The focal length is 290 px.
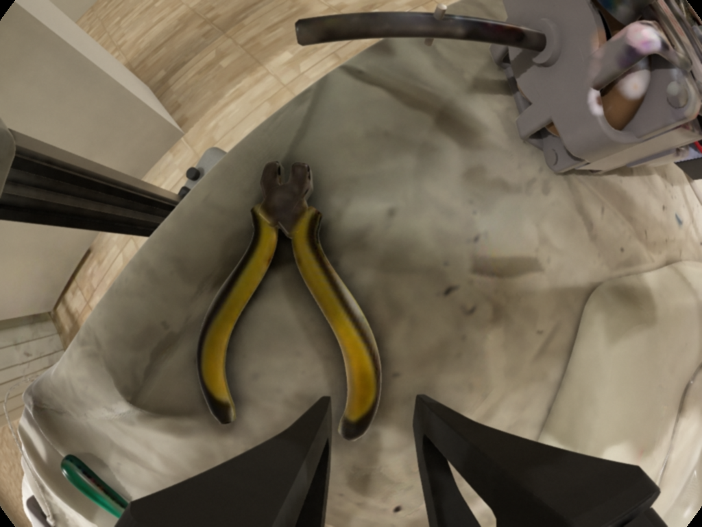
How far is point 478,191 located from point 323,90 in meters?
0.075

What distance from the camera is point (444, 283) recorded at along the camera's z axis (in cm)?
10.8

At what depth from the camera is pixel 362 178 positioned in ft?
0.352

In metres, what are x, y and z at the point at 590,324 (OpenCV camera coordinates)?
(0.112, 0.028, 0.103)

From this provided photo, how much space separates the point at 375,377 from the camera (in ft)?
0.319

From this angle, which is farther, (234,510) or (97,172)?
(97,172)

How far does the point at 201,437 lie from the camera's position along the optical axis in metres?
0.108

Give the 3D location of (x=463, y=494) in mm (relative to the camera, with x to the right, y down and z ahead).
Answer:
(57, 117, 109)

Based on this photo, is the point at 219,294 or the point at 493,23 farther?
the point at 219,294

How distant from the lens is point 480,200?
0.108 m

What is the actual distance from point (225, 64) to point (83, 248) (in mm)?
1063

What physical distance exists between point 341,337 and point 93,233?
1.465 metres

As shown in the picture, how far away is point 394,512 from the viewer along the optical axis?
0.357ft

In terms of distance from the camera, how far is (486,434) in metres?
0.050

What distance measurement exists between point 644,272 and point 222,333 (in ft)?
0.711

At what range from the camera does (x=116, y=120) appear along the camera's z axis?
66.2 centimetres

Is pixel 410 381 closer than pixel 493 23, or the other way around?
pixel 493 23
